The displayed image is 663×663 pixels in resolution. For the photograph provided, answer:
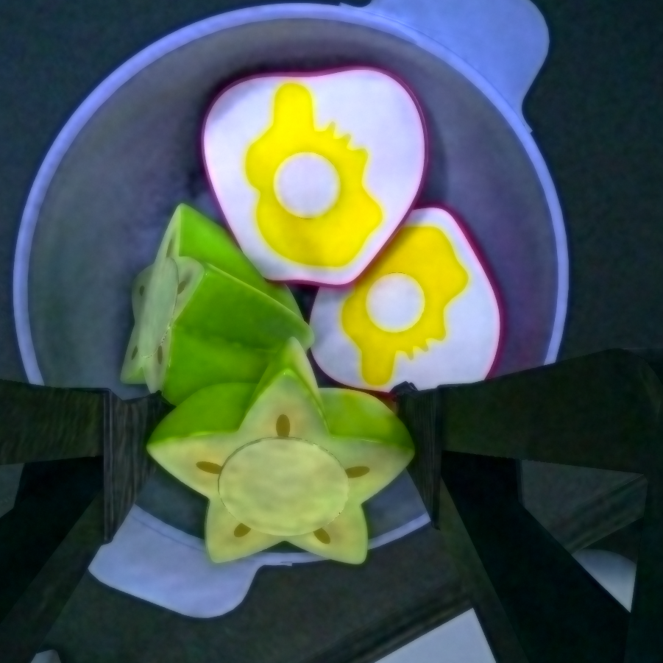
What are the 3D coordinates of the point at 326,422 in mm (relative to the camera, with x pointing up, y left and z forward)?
(-16, 1, 98)

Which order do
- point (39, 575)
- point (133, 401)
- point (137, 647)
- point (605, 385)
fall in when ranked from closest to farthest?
point (605, 385) < point (39, 575) < point (133, 401) < point (137, 647)

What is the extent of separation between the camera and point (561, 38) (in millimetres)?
170

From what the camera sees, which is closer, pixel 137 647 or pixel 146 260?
pixel 146 260

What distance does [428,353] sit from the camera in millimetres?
144

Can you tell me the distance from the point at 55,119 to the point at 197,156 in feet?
0.13

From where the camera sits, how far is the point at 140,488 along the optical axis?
0.10 metres

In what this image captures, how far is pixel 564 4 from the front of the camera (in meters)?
0.17

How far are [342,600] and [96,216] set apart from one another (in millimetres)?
152

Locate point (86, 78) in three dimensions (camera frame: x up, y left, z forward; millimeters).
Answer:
(69, 67, 147)

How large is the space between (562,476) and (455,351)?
0.09m

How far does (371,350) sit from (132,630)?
0.13 meters

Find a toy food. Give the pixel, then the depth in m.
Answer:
(325, 193), 0.133 m

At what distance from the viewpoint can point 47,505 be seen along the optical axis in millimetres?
84

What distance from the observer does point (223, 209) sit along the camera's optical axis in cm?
13.7

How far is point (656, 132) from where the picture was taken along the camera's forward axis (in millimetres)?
182

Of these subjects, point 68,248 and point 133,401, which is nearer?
point 133,401

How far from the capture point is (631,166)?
183 millimetres
